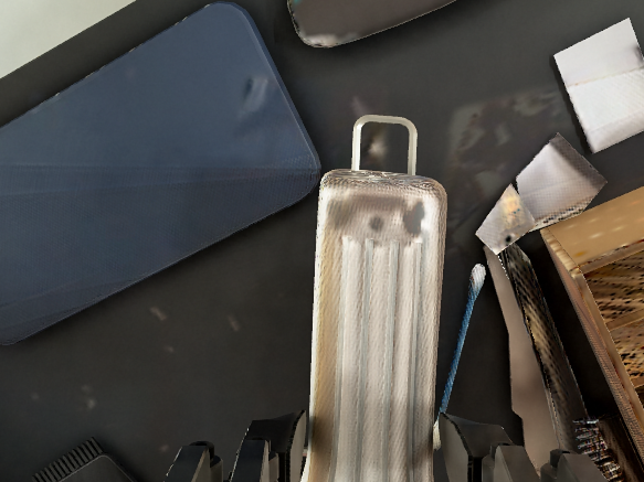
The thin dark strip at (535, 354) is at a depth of 27 centimeters.
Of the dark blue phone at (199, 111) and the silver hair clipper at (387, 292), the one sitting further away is the dark blue phone.
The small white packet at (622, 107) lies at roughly 25 centimeters from the camera.
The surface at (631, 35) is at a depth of 25 centimeters.
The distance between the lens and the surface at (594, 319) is 22 centimeters.
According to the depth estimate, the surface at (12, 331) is 30 centimeters from the camera.
